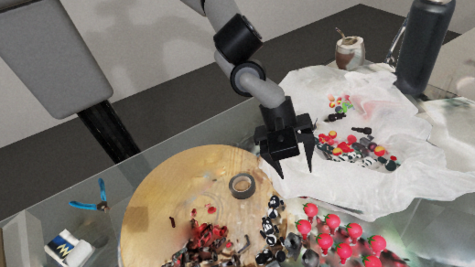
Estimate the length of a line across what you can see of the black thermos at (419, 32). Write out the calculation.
Physical size ≈ 11.5 cm
Endpoints: (401, 26), (442, 41)
Size in the image = √((442 - 401)² + (41 - 26)²) = 44 px
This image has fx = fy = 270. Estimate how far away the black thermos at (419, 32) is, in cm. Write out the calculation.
Depth = focal length × physical size / size in the image = 270 × 11.5 / 44 = 70.6 cm
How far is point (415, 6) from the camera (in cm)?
63.4
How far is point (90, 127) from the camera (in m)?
0.899
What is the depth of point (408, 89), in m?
0.771
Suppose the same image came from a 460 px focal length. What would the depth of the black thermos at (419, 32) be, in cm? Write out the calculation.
Depth = focal length × physical size / size in the image = 460 × 11.5 / 44 = 120.2 cm
